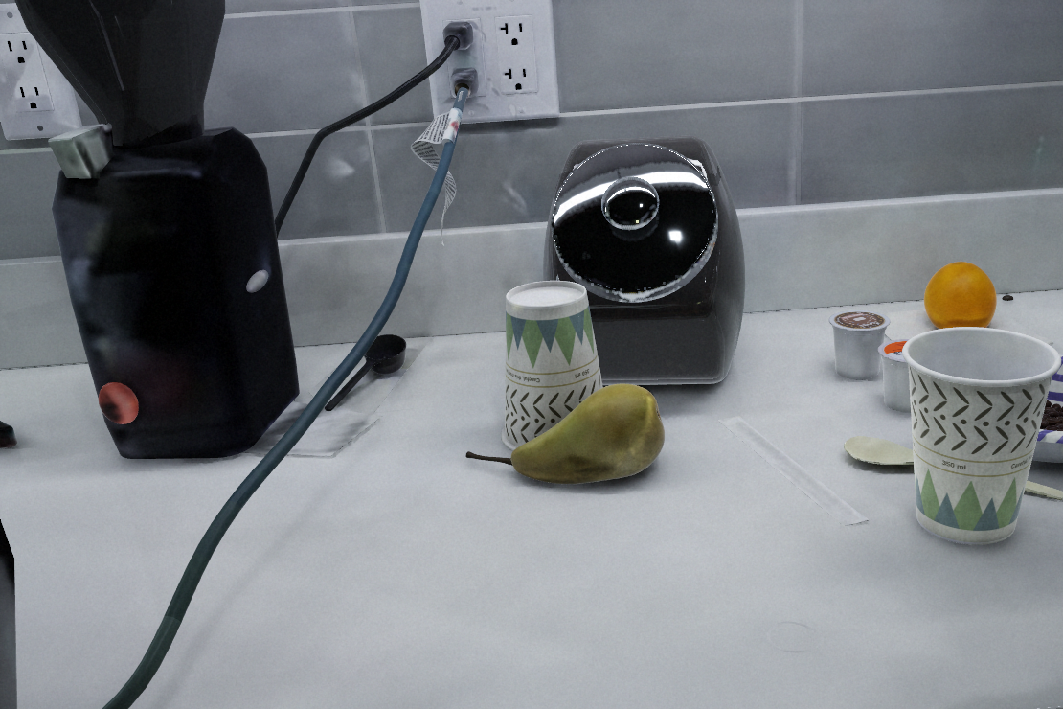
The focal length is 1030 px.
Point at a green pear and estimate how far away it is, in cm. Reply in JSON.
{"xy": [609, 415], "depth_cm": 70.3}
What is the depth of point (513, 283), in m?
1.002
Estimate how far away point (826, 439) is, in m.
0.768
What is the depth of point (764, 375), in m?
0.886
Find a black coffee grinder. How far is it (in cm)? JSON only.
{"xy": [199, 334], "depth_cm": 74.7}
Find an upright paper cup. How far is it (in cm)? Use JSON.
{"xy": [971, 479], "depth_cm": 60.5}
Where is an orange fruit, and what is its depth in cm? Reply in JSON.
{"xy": [945, 305], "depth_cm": 93.6}
